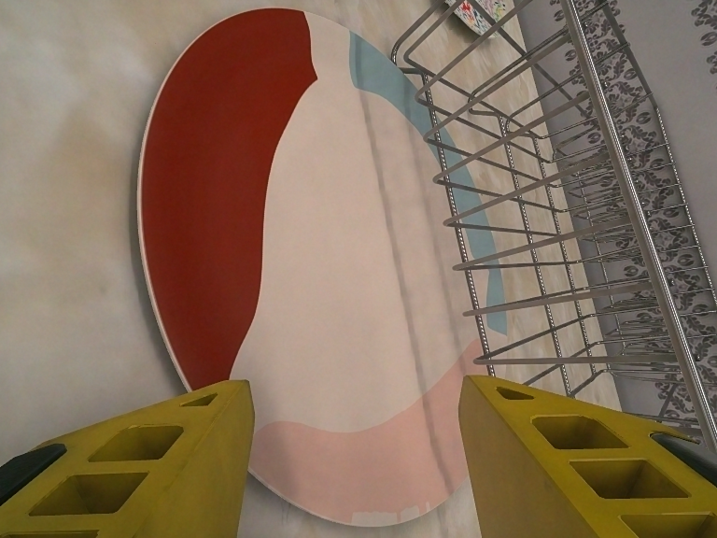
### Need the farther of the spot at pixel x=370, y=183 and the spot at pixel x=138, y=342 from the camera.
The spot at pixel x=370, y=183.

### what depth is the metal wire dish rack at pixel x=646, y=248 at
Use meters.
The depth is 0.142 m.

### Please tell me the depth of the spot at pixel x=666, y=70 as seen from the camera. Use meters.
It's about 0.496 m away.

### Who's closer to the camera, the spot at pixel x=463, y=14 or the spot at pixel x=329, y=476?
Should be the spot at pixel x=329, y=476.

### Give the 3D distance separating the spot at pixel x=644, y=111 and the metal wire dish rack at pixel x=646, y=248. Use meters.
Roughly 0.485 m in a straight line.

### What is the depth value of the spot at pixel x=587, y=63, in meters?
Close to 0.152 m.

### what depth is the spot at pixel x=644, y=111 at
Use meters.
Roughly 0.511 m.

